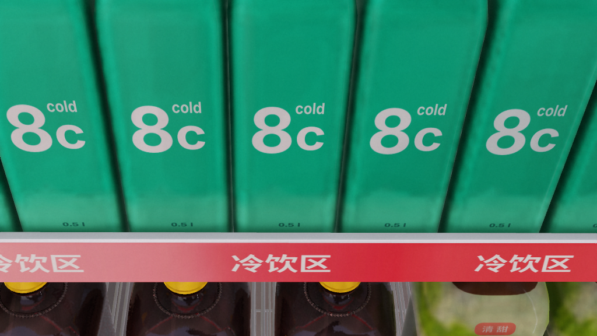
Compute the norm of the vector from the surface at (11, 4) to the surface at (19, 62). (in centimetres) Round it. approximately 3 cm
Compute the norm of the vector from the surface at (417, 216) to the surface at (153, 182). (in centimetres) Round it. approximately 14 cm
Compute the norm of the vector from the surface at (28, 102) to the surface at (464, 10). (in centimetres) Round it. approximately 19 cm
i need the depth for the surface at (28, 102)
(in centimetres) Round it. approximately 38 cm
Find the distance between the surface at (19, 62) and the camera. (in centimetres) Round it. approximately 36 cm
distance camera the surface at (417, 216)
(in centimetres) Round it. approximately 44 cm
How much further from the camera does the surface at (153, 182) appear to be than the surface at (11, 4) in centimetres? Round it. approximately 7 cm
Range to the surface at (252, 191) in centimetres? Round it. approximately 42 cm
